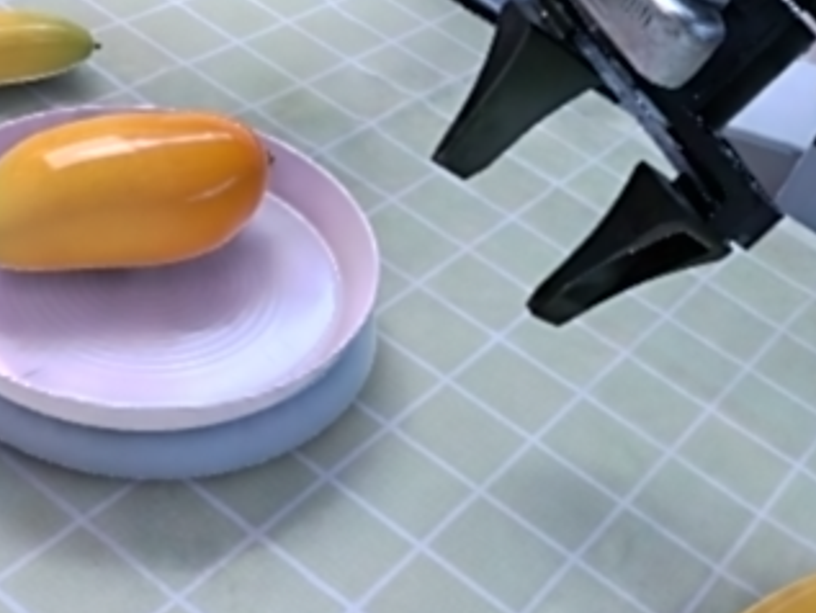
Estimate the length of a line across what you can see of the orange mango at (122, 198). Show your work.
Real span ≈ 6.0 cm
Edge pixels: (119, 116), (126, 265)
Span in the image = √((126 − 119)² + (265 − 116)²) = 149 px
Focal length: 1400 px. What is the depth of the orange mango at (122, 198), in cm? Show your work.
Distance = focal length × real span / span in the image = 1400 × 6.0 / 149 = 56.4 cm
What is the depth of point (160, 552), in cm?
50.5
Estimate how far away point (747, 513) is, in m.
0.601
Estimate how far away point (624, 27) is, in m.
0.430
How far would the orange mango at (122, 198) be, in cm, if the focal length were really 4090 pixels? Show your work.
Distance = focal length × real span / span in the image = 4090 × 6.0 / 149 = 164.7 cm
